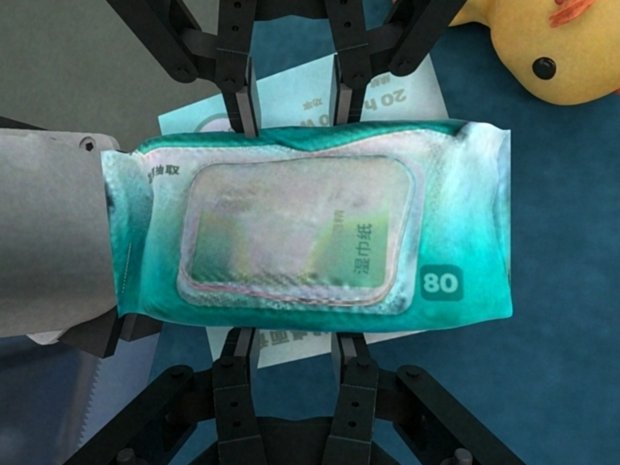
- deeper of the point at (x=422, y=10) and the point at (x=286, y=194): The point at (x=286, y=194).
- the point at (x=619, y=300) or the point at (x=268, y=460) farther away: The point at (x=619, y=300).
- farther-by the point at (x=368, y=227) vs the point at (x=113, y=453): 6.0 cm.
